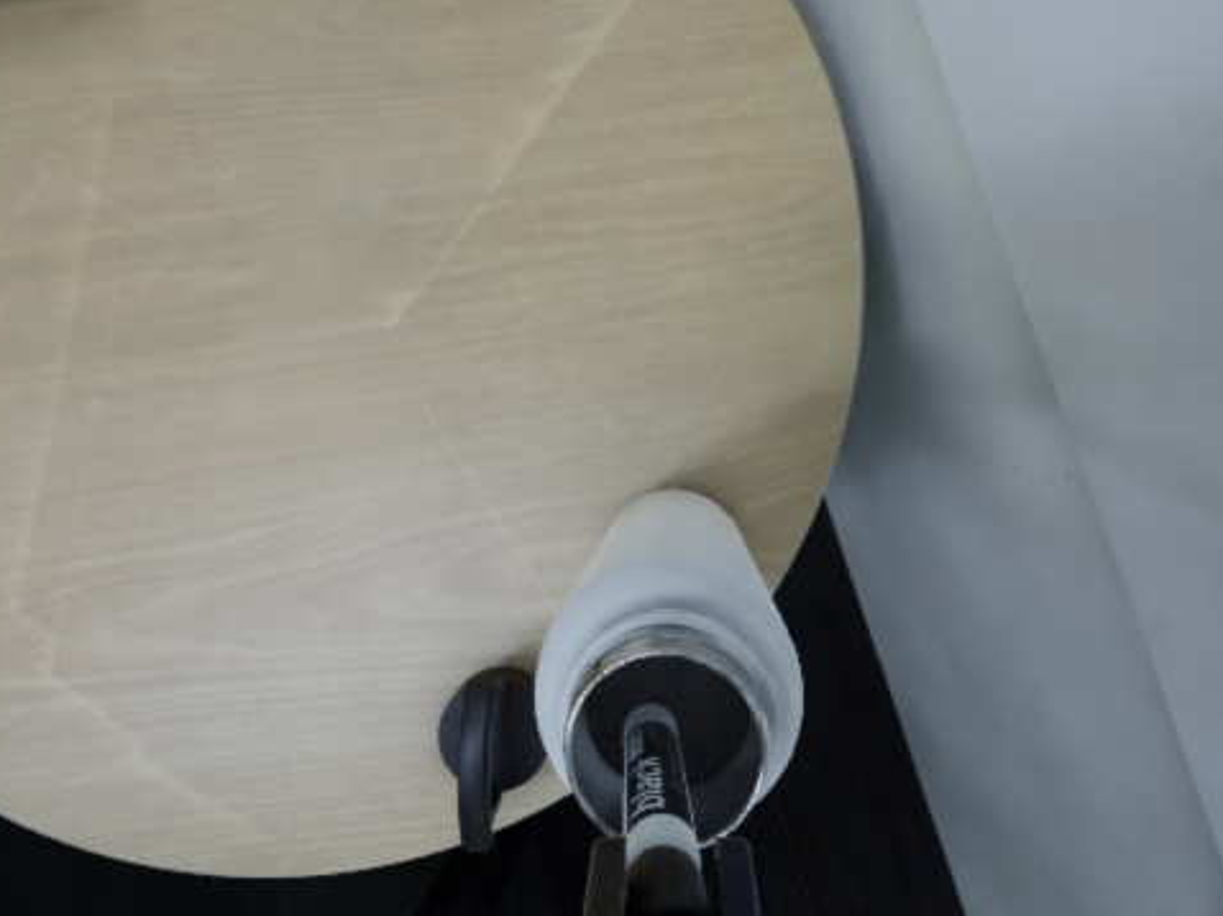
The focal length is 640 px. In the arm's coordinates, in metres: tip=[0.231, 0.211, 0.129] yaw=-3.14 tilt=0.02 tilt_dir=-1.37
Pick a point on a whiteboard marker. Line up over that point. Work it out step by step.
Whiteboard marker: at (661, 791)
Going straight down, the gripper lands at: (669, 779)
Gap right in the picture ≈ -0.002 m
Gap up in the picture ≈ 0.001 m
Picture right, in the arm's axes = (cos(yaw), sin(yaw)) = (cos(-3.14), sin(-3.14)) = (-1.000, -0.002)
Picture up, in the arm's axes = (-sin(yaw), cos(yaw)) = (0.002, -1.000)
Move = gap right × picture right + gap up × picture up = -0.002 × (-1.000, -0.002) + 0.001 × (0.002, -1.000) = (0.002, -0.001) m
Target = tip + move = (0.231, 0.211) + (0.002, -0.001) = (0.233, 0.210) m
Length of the move = √(0.002² + (-0.001)²) = 0.002 m
Lined up before moving (within 0.02 m)? 0.002 < 0.02, so yes
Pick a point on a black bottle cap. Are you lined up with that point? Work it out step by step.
Black bottle cap: at (495, 748)
Going straight down, the gripper lands at: (669, 779)
Gap right in the picture ≈ -0.103 m
Gap up in the picture ≈ -0.105 m (measured in the arm's xy plane; from this camera angle, the point appears above the landing spot)
Picture right, in the arm's axes = (cos(yaw), sin(yaw)) = (cos(-3.14), sin(-3.14)) = (-1.000, -0.002)
Picture up, in the arm's axes = (-sin(yaw), cos(yaw)) = (0.002, -1.000)
Move = gap right × picture right + gap up × picture up = -0.103 × (-1.000, -0.002) + (-0.105) × (0.002, -1.000) = (0.103, 0.105) m
Target = tip + move = (0.231, 0.211) + (0.103, 0.105) = (0.334, 0.316) m
Length of the move = √(0.103² + 0.105²) = 0.147 m
Lined up (within 0.02 m)? 0.147 ≥ 0.02, so no
